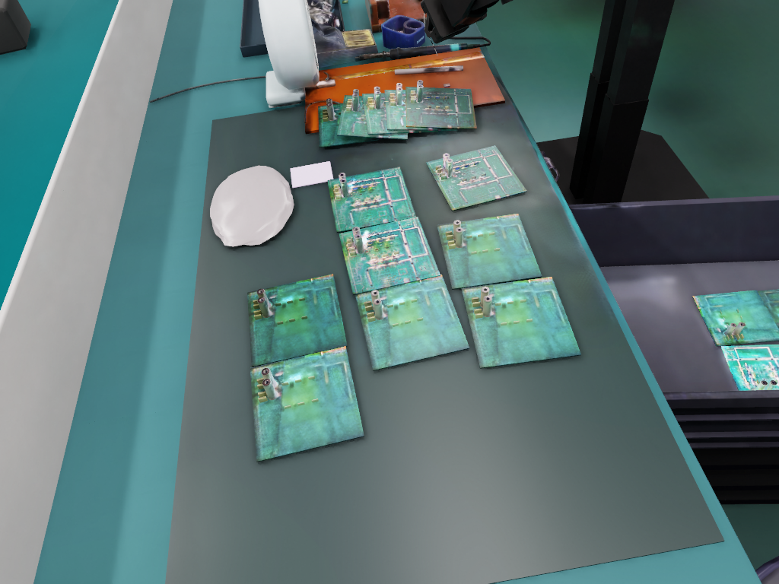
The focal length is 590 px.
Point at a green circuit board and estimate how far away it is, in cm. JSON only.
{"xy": [459, 184], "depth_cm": 92.7}
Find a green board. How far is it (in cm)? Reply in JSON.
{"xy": [287, 416], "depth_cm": 68.4}
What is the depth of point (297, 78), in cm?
105.3
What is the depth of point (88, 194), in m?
0.85
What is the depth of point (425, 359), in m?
0.72
